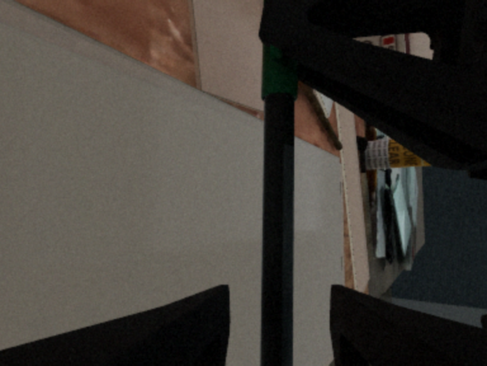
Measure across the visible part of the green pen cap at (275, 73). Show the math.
Actual span ≈ 1.2 cm
Edge pixels: (261, 73), (298, 73)
Apparent span = 298 - 261 = 37 px
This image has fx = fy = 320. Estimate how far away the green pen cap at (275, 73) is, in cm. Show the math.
Depth = focal length · actual span / apparent span = 320 · 1.2 / 37 = 10.4 cm
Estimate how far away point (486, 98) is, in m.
0.071
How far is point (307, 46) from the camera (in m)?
0.093
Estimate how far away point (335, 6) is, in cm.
9.7
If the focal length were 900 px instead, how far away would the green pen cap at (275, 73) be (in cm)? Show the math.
Depth = focal length · actual span / apparent span = 900 · 1.2 / 37 = 29.2 cm
